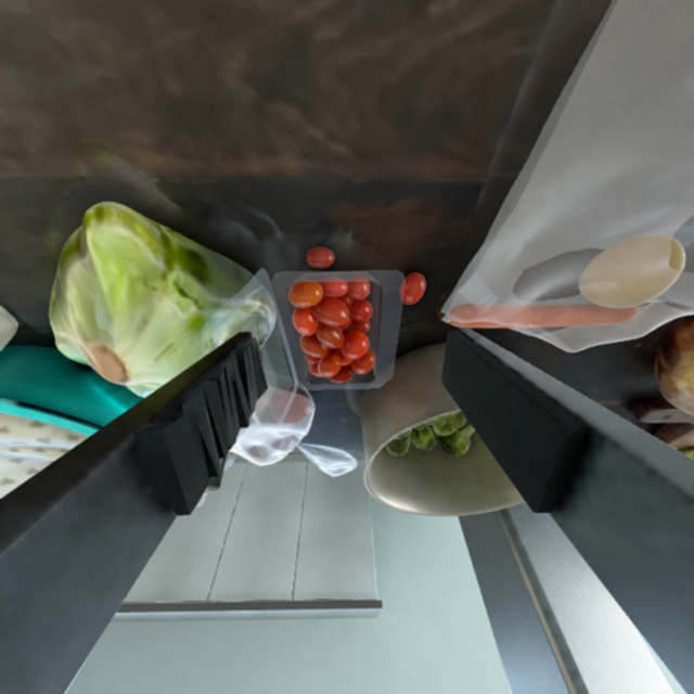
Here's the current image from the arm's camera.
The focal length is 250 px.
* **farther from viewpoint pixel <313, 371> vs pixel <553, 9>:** pixel <313, 371>
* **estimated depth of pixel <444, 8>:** 14.3 cm
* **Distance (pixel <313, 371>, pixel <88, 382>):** 24.5 cm
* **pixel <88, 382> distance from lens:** 27.3 cm
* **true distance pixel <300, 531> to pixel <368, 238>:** 183.5 cm
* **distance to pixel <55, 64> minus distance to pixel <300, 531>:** -139.0 cm
